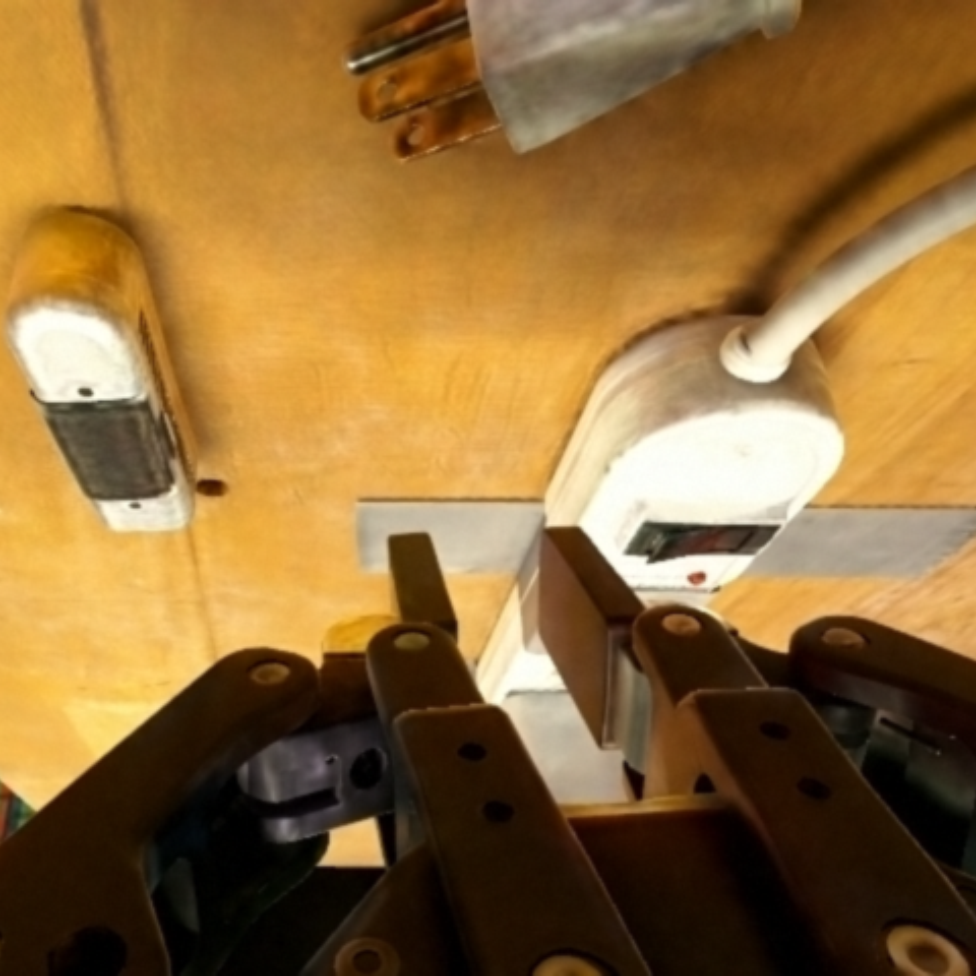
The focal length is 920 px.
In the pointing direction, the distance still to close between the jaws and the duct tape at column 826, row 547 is 10.6 cm.
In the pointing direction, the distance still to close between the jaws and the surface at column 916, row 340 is 4.5 cm.
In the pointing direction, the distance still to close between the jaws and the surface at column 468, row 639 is 16.4 cm.
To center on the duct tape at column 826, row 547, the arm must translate right.
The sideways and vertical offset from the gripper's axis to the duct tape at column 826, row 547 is 13.0 cm right and 4.2 cm down.
